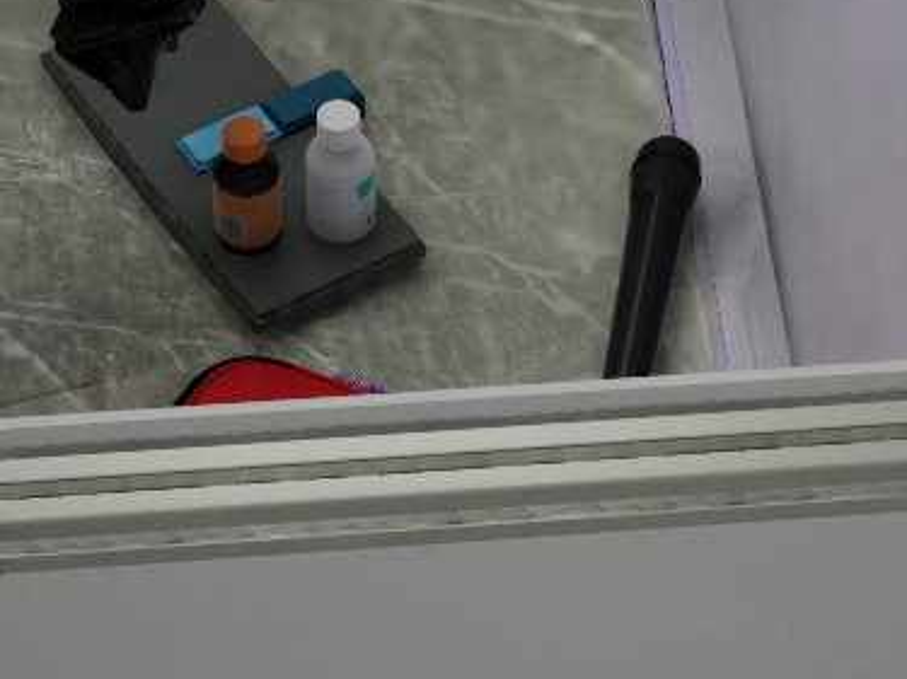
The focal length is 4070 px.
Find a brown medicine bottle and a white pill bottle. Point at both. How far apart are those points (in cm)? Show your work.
Brown medicine bottle: at (260, 228), depth ≈ 262.6 cm
White pill bottle: at (354, 175), depth ≈ 261.0 cm
Gap across the image ≈ 7.1 cm
Depth gap = 262.6 - 261.0 = 1.6 cm
Distance = sqrt(gap across the image^2 + depth gap^2) = sqrt(7.1^2 + 1.6^2) = 7.3 cm
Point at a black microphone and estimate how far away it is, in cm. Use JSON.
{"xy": [644, 269], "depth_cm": 262.9}
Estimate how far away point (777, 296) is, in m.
2.685
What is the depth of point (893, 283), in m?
2.158
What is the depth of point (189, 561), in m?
1.529
